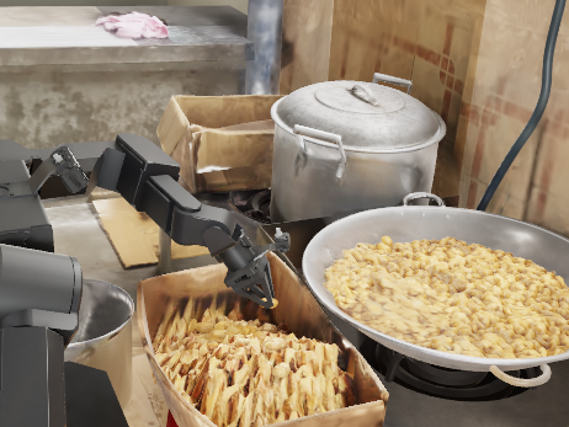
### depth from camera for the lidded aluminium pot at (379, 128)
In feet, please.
It's 6.2 feet away.

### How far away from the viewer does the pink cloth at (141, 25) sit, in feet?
I'd estimate 9.5 feet.

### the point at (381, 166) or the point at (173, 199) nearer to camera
The point at (173, 199) sits closer.

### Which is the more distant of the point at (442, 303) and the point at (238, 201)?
The point at (238, 201) is farther.

